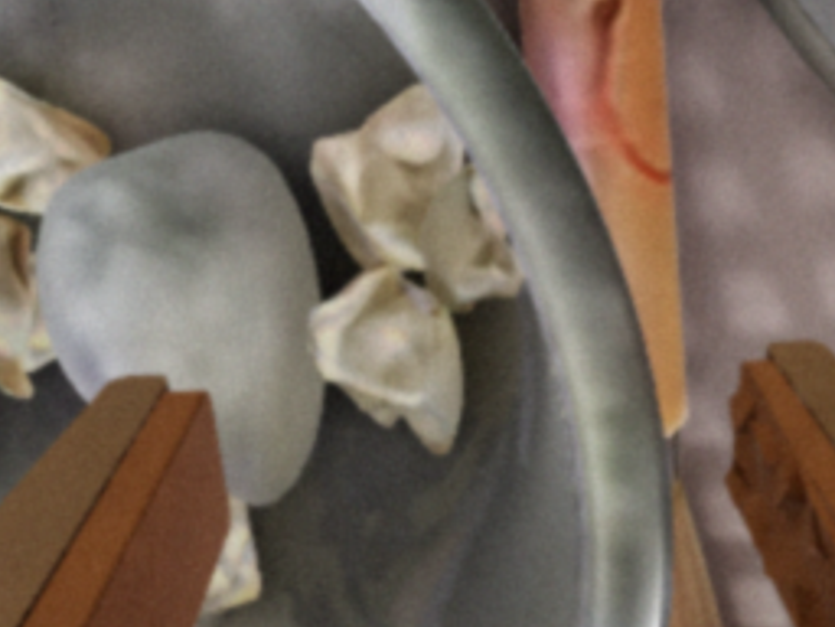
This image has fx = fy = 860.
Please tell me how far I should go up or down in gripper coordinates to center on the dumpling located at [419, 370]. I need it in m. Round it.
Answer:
The gripper should go 0.06m down.
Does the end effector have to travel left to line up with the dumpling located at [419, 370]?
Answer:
yes
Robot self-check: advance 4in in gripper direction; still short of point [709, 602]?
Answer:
no
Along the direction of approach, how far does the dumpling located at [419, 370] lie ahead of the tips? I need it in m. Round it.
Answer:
Roughly 0.11m ahead of the tips.
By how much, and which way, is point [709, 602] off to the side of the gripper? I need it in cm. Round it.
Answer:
It comes to 5cm to the right.
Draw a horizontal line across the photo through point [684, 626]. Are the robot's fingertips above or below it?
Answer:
The robot's fingertips appear above point [684, 626] in the photo.
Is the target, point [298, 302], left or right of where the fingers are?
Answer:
Easy: left.
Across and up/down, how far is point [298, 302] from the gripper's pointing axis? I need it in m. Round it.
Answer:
Shift 0.04m to the left and 0.05m down.
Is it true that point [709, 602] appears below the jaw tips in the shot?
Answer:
Yes.
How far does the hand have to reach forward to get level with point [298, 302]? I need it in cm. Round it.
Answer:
13cm or so.
